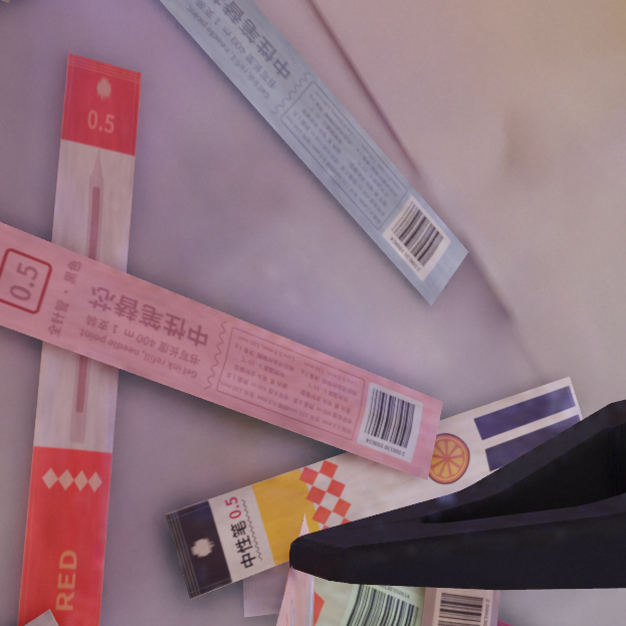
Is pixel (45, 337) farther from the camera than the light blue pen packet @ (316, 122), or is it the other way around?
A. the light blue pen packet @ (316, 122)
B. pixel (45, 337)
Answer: A.
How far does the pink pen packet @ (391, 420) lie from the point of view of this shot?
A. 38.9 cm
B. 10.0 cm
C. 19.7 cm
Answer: A.
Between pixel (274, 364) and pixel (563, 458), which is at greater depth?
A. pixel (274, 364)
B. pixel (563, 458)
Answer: A.
